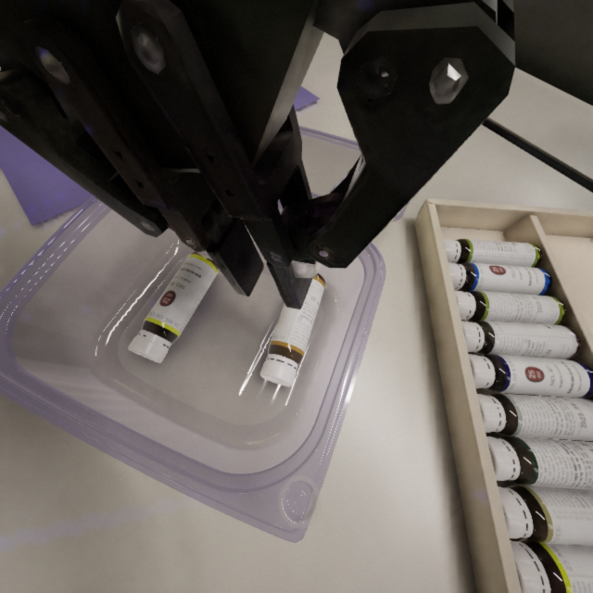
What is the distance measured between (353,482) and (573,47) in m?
0.59

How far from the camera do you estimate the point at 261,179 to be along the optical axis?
0.07 meters

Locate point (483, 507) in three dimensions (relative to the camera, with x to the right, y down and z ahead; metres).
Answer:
(0.095, 0.107, 0.133)

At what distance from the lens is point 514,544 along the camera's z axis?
0.13 metres

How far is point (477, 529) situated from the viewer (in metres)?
0.14

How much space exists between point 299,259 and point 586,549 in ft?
0.66

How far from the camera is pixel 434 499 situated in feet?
0.50

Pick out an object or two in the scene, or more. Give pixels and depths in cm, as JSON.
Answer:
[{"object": "small bottle", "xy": [186, 299], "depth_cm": 17.4}]

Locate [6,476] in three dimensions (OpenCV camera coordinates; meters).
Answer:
(-0.162, 0.101, 0.147)

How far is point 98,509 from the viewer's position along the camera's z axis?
0.14 meters

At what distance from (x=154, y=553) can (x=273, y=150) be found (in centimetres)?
19.7

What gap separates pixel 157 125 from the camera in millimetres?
64

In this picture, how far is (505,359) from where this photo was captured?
0.17 m

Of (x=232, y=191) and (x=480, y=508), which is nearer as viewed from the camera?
(x=232, y=191)

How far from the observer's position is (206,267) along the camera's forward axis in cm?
18.6

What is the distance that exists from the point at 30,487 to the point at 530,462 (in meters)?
0.27

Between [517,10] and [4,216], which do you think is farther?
[517,10]

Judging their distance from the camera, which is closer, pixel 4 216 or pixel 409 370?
pixel 409 370
